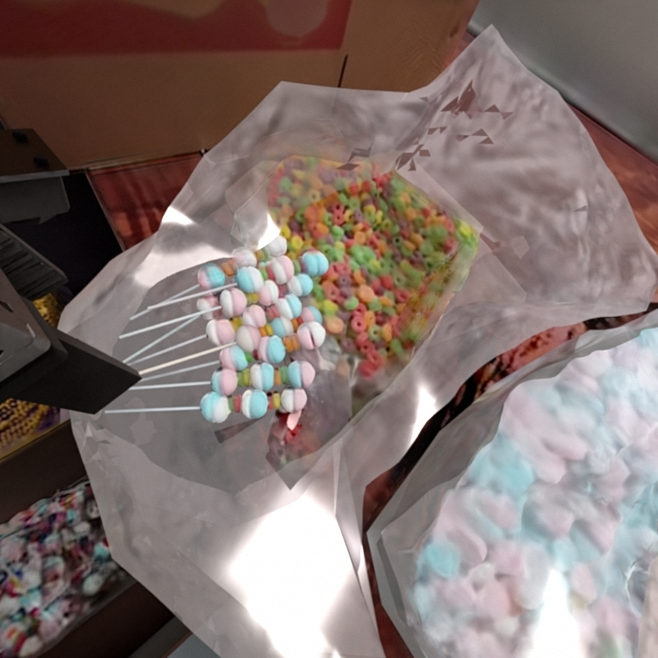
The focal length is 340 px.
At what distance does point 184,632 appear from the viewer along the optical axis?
385 millimetres

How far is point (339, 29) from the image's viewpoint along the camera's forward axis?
1.630 ft

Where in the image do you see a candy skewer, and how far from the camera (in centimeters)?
(303, 377), 33.3 centimeters

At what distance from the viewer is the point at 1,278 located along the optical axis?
0.10 m

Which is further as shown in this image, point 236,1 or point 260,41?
point 260,41

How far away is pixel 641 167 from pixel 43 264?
1218 millimetres

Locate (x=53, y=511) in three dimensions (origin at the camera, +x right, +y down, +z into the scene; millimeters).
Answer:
(-471, 312, 574)

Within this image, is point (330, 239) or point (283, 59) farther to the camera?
point (283, 59)

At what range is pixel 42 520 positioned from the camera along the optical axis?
1.823 ft

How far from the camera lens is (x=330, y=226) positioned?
431 millimetres

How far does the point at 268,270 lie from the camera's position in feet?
1.13

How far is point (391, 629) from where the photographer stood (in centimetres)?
28.5

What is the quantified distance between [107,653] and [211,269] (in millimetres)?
846

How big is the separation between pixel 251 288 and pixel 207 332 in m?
0.06

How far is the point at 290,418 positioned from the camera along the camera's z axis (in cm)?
35.5

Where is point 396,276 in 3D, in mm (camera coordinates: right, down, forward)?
(83, -65, 418)

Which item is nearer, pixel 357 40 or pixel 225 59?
pixel 225 59

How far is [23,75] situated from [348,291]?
1.373 feet
